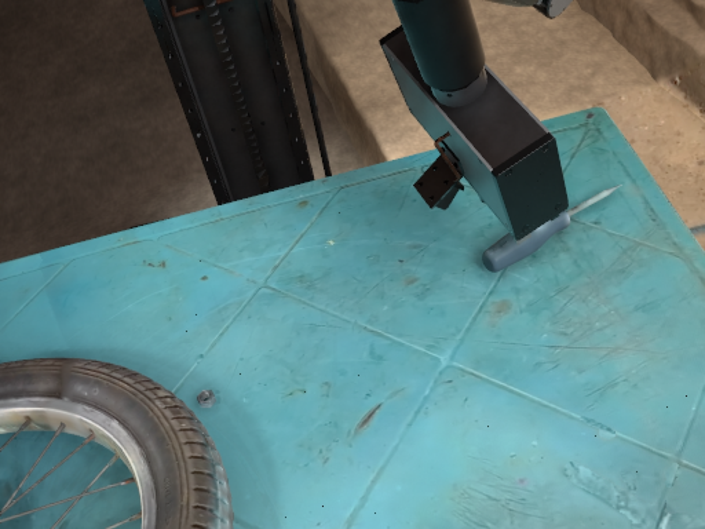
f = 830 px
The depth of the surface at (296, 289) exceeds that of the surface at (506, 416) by four inches.
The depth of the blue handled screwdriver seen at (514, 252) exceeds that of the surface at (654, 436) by four inches.
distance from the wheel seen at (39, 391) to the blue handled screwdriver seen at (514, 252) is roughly sixteen inches
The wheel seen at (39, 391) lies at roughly twenty-five inches from the camera.
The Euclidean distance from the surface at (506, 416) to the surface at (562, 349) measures three inches.
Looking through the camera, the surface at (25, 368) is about twenty-six inches away.
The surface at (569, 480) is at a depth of twenty-three inches.
